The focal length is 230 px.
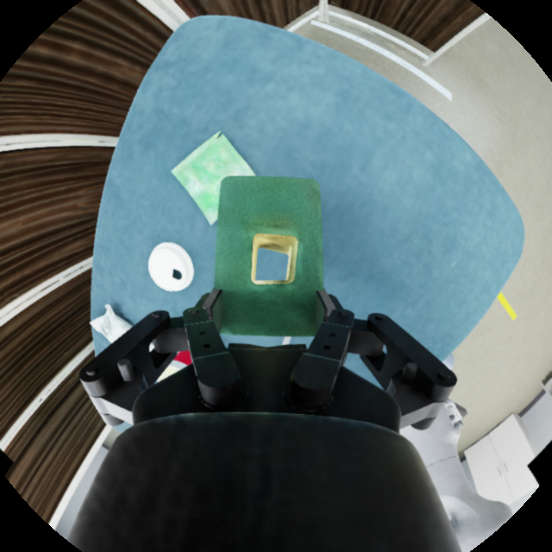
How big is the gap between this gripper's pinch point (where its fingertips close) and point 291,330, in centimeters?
2.6

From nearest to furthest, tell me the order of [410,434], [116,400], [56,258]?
[116,400], [410,434], [56,258]

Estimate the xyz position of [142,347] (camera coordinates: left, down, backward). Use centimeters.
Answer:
(5.6, 3.0, -8.3)

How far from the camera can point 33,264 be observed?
1.667ft

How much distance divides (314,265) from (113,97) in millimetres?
826

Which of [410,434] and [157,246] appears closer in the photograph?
[157,246]

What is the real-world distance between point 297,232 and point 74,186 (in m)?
0.970

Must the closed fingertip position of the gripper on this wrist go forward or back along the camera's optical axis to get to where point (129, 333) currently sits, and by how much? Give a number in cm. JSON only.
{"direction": "back", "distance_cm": 6.9}

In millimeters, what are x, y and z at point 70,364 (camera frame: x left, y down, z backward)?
(1057, 454, -800)

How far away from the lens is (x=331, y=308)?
121 millimetres

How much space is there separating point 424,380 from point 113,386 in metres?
0.112

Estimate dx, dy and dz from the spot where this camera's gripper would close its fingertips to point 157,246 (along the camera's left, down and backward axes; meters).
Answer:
(0.176, -0.062, -0.164)

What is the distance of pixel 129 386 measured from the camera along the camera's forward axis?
66 mm

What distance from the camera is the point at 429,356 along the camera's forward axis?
7.4 centimetres

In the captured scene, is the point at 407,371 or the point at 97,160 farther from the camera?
the point at 97,160

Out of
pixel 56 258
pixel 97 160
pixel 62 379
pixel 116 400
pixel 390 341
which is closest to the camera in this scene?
pixel 116 400

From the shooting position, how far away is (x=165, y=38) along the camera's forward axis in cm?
31.3

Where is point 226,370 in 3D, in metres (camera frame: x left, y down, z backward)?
(0.014, 0.027, -0.061)

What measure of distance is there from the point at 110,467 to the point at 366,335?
0.110m

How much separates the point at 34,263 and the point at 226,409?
0.981 meters

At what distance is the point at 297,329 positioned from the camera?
142mm

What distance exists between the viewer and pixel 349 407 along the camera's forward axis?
57mm

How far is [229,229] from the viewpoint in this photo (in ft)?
0.489

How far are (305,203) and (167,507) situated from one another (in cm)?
16.0

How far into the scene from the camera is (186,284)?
1.112 feet

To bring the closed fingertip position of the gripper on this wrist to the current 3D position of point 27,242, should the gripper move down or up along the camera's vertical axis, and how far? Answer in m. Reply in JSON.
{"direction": "up", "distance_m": 0.131}

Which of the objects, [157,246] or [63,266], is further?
[63,266]
